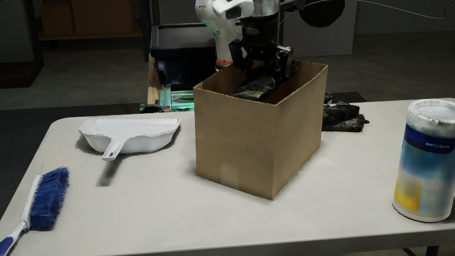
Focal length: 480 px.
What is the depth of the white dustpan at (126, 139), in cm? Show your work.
Real span ≈ 20.5 cm
Edge pixels: (86, 139), (171, 139)
Span in the image = 171 - 86 = 85 px
Distance from the camera = focal length × real span / span in the image = 480 × 20.5 / 85 = 115.8 cm
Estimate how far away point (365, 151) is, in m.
1.168
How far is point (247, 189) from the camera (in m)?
1.005
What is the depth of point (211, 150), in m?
1.016
